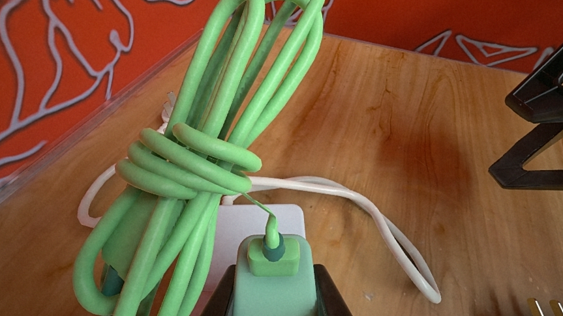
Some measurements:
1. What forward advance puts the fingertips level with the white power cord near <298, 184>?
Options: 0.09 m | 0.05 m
0.09 m
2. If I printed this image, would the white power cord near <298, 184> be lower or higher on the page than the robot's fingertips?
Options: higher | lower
higher
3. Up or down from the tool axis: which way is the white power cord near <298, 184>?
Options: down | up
down
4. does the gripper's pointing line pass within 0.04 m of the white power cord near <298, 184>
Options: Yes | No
Yes
